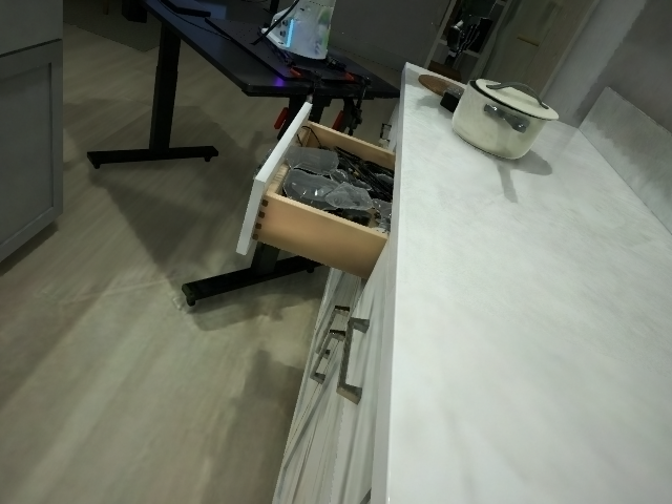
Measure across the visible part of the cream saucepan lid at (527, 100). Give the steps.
Physical span ≈ 19.5 cm
Endpoints: (483, 78), (558, 116)
Apparent span = √((558 - 483)² + (116 - 78)²) = 84 px
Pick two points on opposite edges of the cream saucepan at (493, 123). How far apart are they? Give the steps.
Physical span ≈ 19.1 cm
Endpoints: (458, 103), (532, 145)
Apparent span = √((532 - 458)² + (145 - 103)²) = 85 px
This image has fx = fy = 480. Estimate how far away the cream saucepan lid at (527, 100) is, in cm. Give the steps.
Distance = focal length · physical span / apparent span = 480 · 19.5 / 84 = 111.4 cm
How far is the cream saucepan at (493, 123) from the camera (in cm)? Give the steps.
Distance = focal length · physical span / apparent span = 480 · 19.1 / 85 = 107.9 cm
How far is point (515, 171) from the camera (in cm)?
103.8
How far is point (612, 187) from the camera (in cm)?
119.1
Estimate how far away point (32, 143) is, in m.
1.46
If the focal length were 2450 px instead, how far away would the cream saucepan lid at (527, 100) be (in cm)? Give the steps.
Distance = focal length · physical span / apparent span = 2450 · 19.5 / 84 = 568.8 cm
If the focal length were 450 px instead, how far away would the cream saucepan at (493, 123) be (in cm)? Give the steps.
Distance = focal length · physical span / apparent span = 450 · 19.1 / 85 = 101.1 cm
